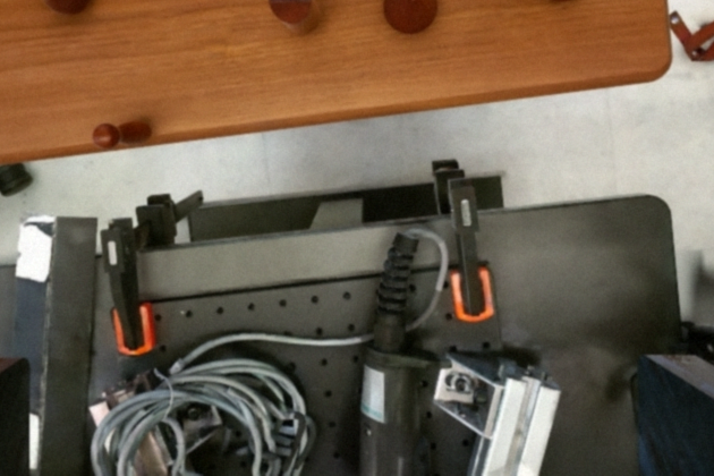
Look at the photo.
### What is the distance that the fingertips are from pixel <342, 387>? Report lengths in inches. Digits only.
16.6

### State the gripper-frame displacement from the fingertips to pixel <338, 119>. Report lengths in inches. Digits only. Use signs: + is left and up and forward.
-0.3, 2.7, 15.1

### What's the straight-line gap from fingertip to pixel <217, 347>? Report lengths in inches. Digits only.
16.8

